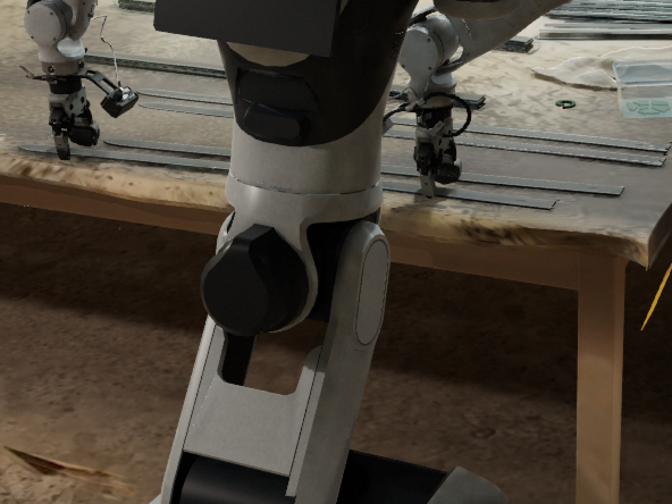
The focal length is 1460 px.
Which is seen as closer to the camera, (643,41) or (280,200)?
(280,200)

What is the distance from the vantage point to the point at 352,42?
77.42 inches

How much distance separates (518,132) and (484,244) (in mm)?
392

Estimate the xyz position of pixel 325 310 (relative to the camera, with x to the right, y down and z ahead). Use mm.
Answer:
(-16, 85, 2121)

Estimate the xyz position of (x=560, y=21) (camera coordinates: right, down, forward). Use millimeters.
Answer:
(493, -508, 3220)

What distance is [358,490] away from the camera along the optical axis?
103.06 inches

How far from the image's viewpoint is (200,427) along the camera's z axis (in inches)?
84.50

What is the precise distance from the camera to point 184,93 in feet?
9.60

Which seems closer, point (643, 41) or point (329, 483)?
point (329, 483)

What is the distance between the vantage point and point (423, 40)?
7.371ft

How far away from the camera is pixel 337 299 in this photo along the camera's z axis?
82.86 inches

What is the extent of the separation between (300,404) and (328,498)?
0.504 ft

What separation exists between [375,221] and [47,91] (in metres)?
1.03

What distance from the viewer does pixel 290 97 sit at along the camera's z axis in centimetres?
202.1

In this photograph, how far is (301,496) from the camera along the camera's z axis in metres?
2.06

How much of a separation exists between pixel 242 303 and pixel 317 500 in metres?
0.31

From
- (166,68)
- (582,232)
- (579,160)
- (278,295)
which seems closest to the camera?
(278,295)

